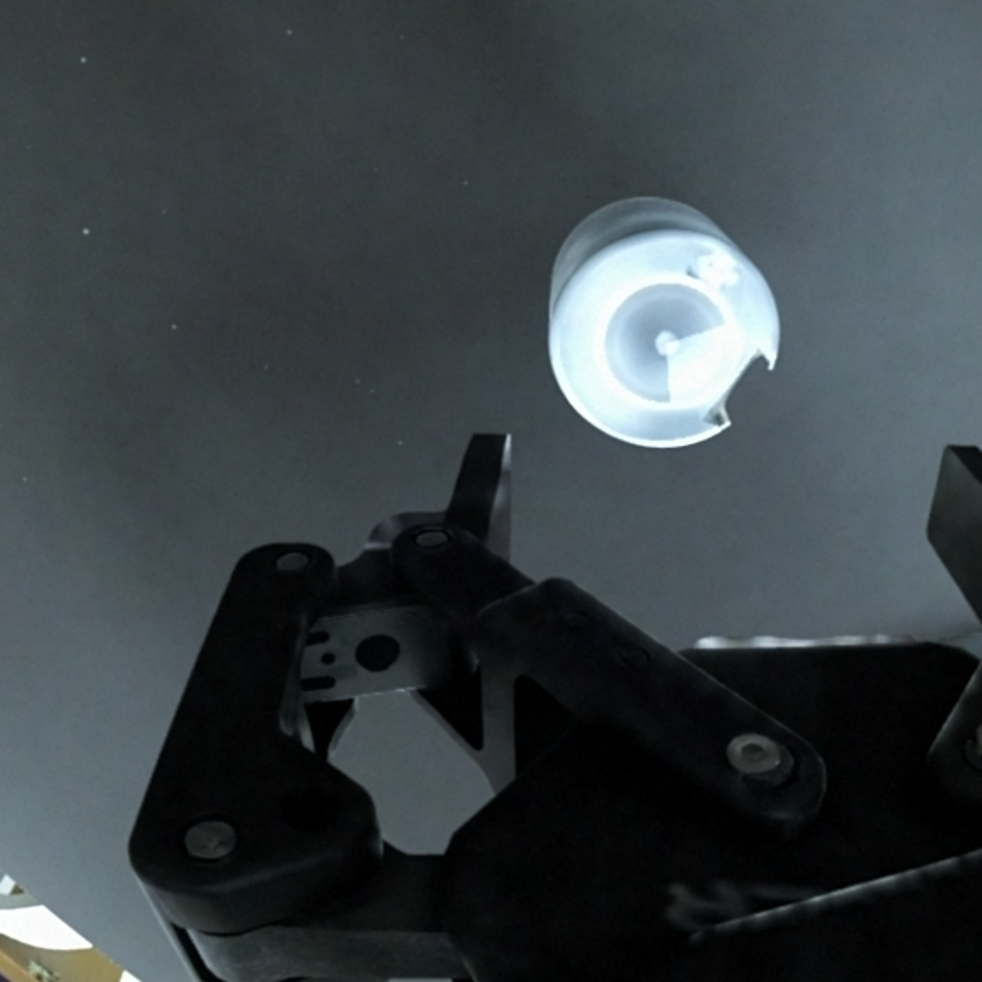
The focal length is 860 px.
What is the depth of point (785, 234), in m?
0.249
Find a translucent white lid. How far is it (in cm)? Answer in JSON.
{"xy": [686, 295], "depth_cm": 20.6}
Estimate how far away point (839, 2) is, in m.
0.219
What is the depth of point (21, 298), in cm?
25.0
